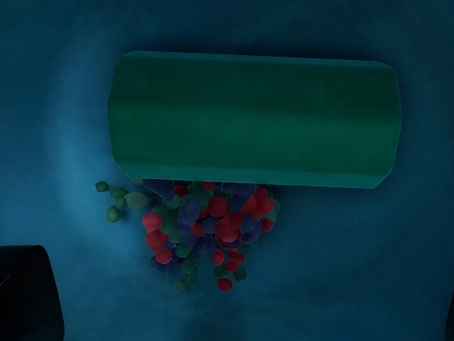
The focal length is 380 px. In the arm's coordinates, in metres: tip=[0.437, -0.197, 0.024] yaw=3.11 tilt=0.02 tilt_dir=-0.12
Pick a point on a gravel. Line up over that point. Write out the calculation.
Gravel: pixel (187, 280)
Going straight down, the gripper lands at: (254, 176)
Gap right in the picture ≈ -0.023 m
Gap up in the picture ≈ -0.038 m
Picture right, in the arm's axes = (cos(yaw), sin(yaw)) = (cos(3.11), sin(3.11)) = (-1.000, 0.032)
Picture up, in the arm's axes = (-sin(yaw), cos(yaw)) = (-0.032, -1.000)
Move = gap right * picture right + gap up * picture up = -0.023 * (-1.000, 0.032) + (-0.038) * (-0.032, -1.000) = (0.024, 0.037) m
Goal = tip + move = (0.437, -0.197) + (0.024, 0.037) = (0.461, -0.160) m
Distance to move = sqrt(0.024^2 + 0.037^2) = 0.044 m
Lined up before moving (within 0.02 m)? 0.044 >= 0.02, so no
